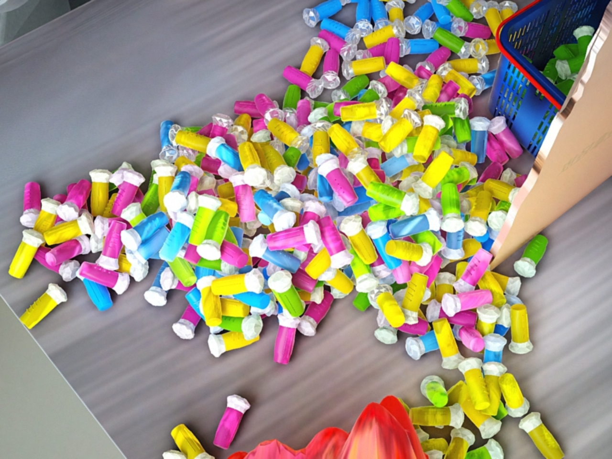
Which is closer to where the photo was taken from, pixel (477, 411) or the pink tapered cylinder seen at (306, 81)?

pixel (477, 411)

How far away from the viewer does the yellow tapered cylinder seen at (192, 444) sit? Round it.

38 inches

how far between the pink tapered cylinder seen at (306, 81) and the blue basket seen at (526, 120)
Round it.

11 inches

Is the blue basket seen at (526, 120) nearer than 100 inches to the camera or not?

yep

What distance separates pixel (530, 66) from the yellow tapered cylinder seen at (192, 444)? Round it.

22 inches

